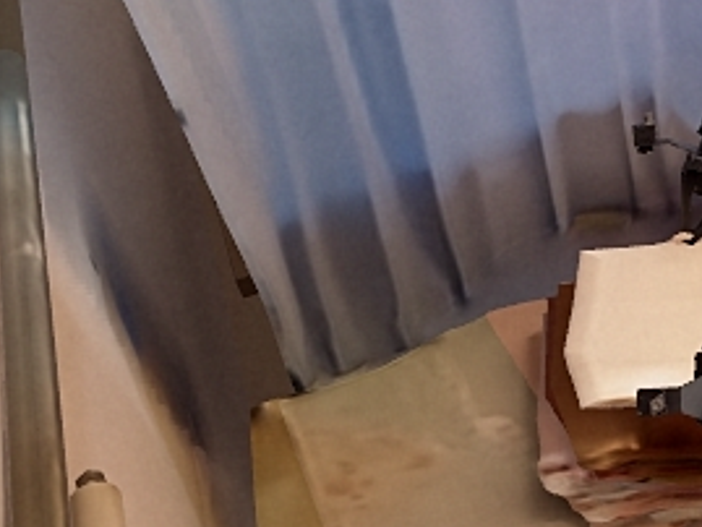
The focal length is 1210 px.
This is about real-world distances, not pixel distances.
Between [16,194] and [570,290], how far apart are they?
2.230ft

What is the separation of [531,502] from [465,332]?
28.6 centimetres

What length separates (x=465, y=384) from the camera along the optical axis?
1550 millimetres

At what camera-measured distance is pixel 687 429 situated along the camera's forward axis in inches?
51.39

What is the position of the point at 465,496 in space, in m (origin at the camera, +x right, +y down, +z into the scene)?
(0.137, 0.279, 1.431)

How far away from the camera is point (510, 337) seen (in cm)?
158.5

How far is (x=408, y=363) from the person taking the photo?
159.8 centimetres

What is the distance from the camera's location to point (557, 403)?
1.384 m

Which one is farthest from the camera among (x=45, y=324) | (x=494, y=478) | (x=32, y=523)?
(x=494, y=478)

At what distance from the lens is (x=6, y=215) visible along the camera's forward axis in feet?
3.586

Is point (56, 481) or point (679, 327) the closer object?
point (56, 481)

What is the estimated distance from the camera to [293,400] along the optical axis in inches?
63.16

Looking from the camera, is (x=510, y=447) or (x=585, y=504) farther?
(x=510, y=447)

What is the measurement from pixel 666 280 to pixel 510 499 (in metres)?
0.314

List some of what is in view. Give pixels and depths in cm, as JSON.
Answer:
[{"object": "folded mustard-brown garment", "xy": [661, 476], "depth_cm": 130.6}]

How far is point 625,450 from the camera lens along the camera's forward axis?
1294mm

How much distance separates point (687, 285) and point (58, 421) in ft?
2.470

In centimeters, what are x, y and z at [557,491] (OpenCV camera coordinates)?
(23.1, 25.6, 134.1)
